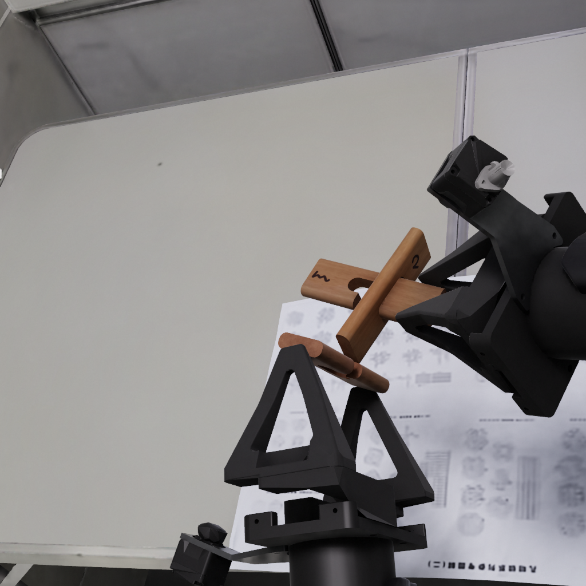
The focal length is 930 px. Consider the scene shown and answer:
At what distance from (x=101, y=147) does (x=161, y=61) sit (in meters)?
0.260

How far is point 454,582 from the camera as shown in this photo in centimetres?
138.2

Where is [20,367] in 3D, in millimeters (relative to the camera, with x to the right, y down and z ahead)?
(-283, 78, 965)

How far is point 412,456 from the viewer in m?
0.560

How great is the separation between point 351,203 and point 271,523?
528 mm

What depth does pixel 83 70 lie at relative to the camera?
1.412 metres

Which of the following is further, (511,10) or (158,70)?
(158,70)

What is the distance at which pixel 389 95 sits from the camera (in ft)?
3.407

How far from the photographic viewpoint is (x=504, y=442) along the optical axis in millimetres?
723

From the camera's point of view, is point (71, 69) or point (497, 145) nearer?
point (497, 145)

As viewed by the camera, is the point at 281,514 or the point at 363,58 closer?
the point at 281,514

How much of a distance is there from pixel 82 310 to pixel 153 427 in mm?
196

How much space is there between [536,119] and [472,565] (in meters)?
0.472

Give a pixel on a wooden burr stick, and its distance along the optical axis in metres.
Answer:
(327, 360), 0.506 metres

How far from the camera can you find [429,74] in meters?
1.037

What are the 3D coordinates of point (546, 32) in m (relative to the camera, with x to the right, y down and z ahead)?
(0.329, -0.337, 1.202)

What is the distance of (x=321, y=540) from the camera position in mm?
480

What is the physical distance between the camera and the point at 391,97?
3.394 ft
